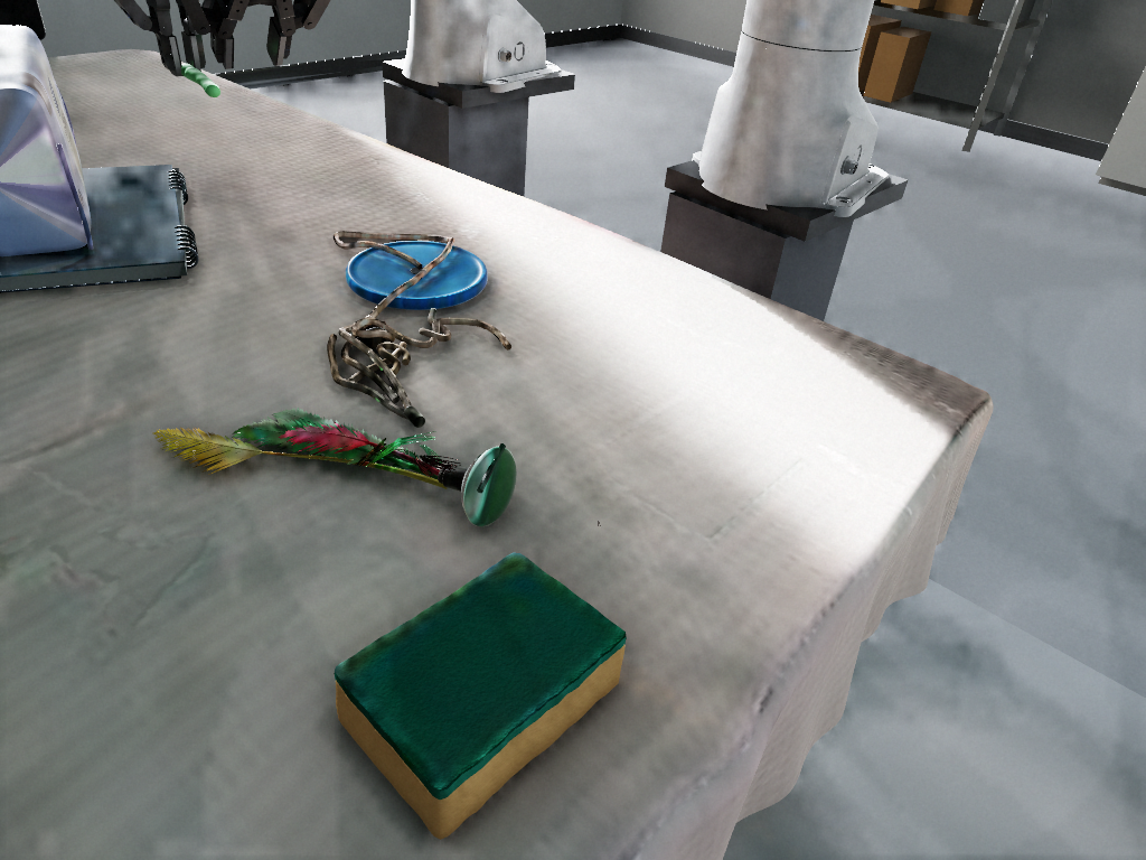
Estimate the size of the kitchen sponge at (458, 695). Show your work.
Physical size ≈ 9.9 cm
Opposite edges: (375, 765), (578, 596)
Size in the image = sqrt((578 - 375)^2 + (765 - 596)^2) = 264 px
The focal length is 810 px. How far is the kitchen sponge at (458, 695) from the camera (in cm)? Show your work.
Distance from the camera = focal length * physical size / size in the image = 810 * 9.9 / 264 = 30.4 cm
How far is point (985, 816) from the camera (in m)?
1.11
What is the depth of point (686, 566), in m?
0.40
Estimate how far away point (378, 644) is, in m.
0.31
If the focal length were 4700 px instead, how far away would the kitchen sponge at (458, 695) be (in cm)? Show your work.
Distance from the camera = focal length * physical size / size in the image = 4700 * 9.9 / 264 = 176.2 cm
